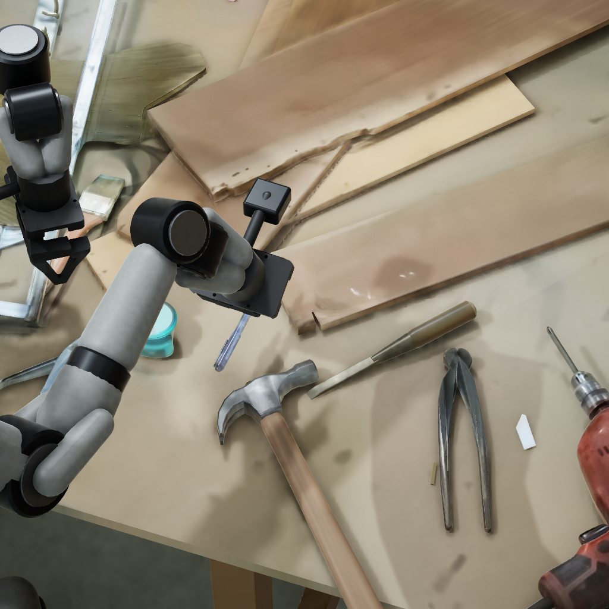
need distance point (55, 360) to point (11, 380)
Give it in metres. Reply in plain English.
Around 0.05 m.

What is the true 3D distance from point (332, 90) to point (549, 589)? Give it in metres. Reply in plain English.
Close to 0.75 m.

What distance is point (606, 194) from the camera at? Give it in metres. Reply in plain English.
Around 2.38 m.

